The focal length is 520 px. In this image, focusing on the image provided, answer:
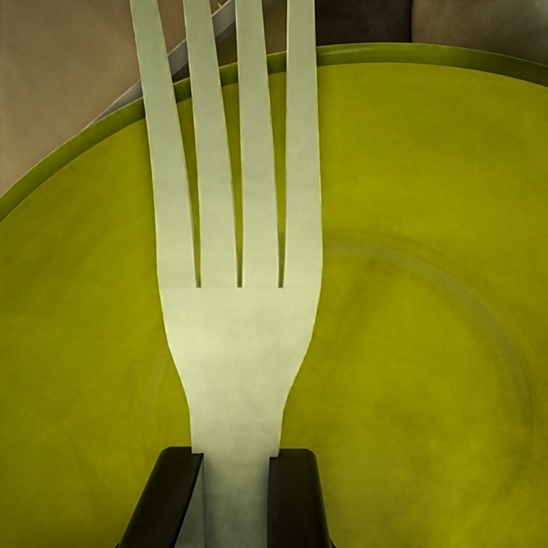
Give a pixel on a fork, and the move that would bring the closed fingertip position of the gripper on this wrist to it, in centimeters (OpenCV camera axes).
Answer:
(218, 325), offset (-0.3, -2.8, -0.1)

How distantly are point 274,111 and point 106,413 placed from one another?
0.307ft

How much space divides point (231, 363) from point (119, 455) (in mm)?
85

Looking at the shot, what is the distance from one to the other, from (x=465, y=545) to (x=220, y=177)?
0.456 feet

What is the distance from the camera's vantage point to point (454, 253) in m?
0.137

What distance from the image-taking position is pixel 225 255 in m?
0.079

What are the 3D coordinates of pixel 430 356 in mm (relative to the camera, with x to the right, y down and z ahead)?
(44, 23, 149)

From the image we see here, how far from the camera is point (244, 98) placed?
68 mm

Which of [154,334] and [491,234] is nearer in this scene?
[491,234]

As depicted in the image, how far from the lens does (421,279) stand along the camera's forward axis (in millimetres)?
146

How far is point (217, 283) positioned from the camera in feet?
0.261

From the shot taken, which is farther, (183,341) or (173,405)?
(173,405)

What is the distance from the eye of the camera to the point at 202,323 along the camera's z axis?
0.079m

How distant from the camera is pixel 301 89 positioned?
0.217 ft

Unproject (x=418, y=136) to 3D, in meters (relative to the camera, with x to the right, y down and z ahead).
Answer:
(0.026, -0.025, 0.096)

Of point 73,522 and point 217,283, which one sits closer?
point 217,283

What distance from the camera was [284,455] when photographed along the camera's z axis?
7.4 cm

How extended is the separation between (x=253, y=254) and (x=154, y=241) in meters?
0.042
